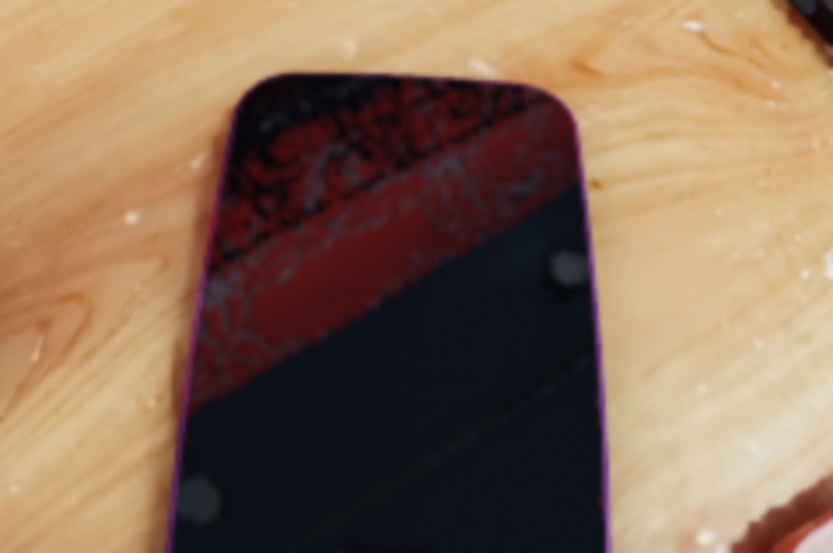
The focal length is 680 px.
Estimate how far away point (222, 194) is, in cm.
12.3
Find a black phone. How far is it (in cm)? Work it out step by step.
Location: (400, 523)
Endpoints: (175, 462), (608, 476)
Apparent size = sqrt((608 - 175)^2 + (476 - 462)^2) = 433 px
Physical size ≈ 7.1 cm
Distance = focal length * physical size / apparent size = 680 * 7.1 / 433 = 11.2 cm
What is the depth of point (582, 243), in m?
0.122
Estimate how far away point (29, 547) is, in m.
0.110
